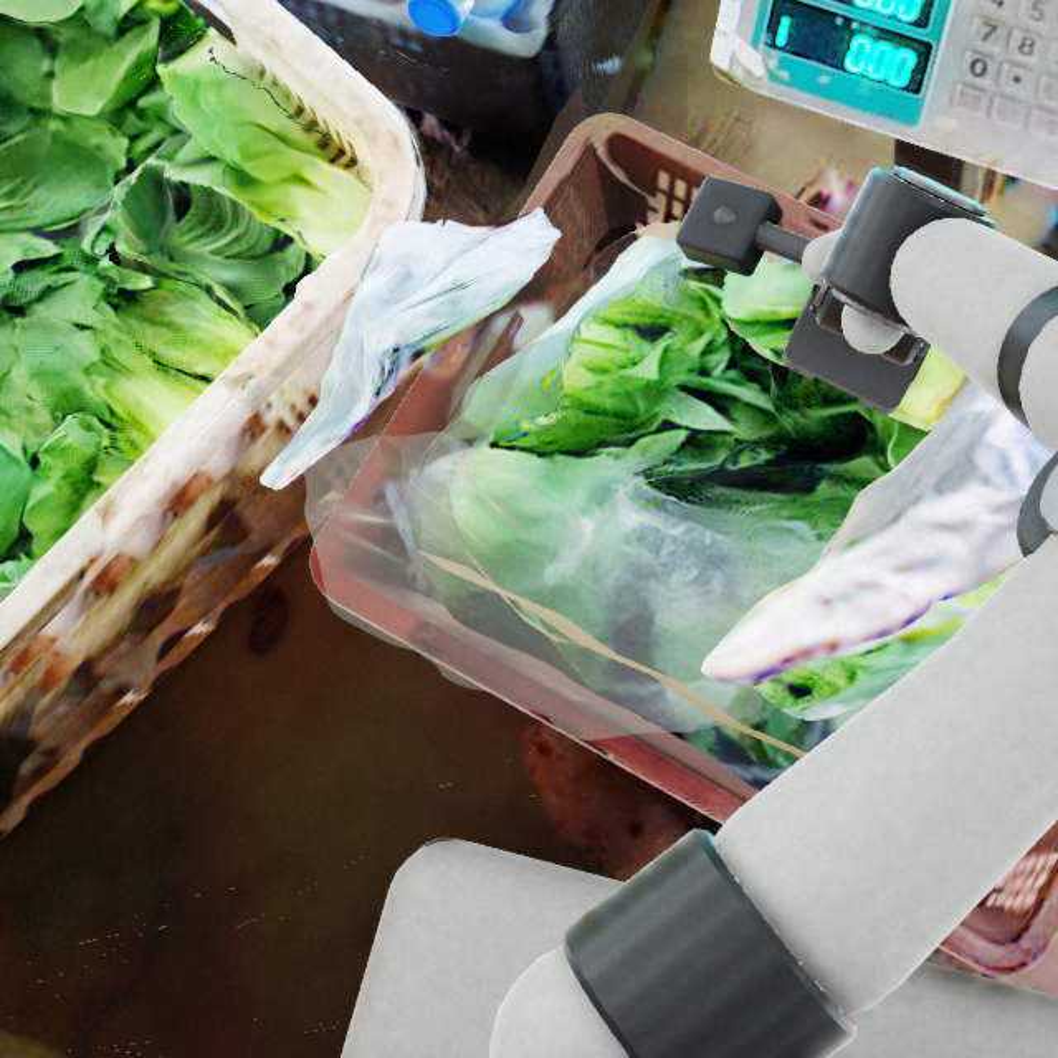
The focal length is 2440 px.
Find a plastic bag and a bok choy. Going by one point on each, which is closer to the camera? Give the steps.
Plastic bag: pixel (624, 627), depth: about 129.9 cm
Bok choy: pixel (250, 124), depth: about 144.5 cm
Depths: 129.9 < 144.5
Closer to the camera: plastic bag
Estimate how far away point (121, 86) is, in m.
1.496
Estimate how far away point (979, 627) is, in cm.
82.3
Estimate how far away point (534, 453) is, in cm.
142.0
